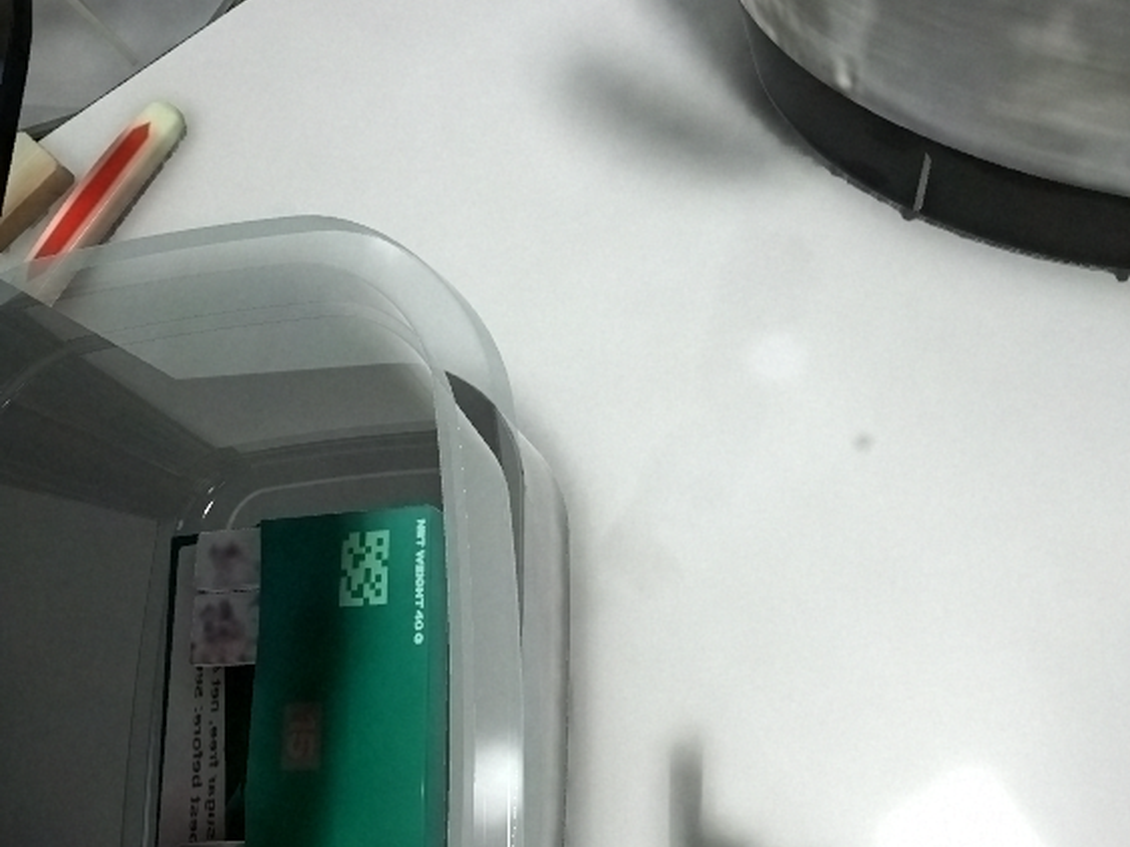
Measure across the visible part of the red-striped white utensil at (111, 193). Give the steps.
Real span ≈ 1.6 cm
Edges: (86, 174), (126, 204)
Span in pixels = √((126 − 86)² + (204 − 174)²) = 50 px
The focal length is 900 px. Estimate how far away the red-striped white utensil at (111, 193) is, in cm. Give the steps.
Depth = focal length × real span / span in pixels = 900 × 1.6 / 50 = 28.8 cm
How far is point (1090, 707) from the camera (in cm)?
20.4
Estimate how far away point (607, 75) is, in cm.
27.3
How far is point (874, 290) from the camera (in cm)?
23.9
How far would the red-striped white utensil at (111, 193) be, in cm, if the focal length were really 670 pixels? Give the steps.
Depth = focal length × real span / span in pixels = 670 × 1.6 / 50 = 21.4 cm
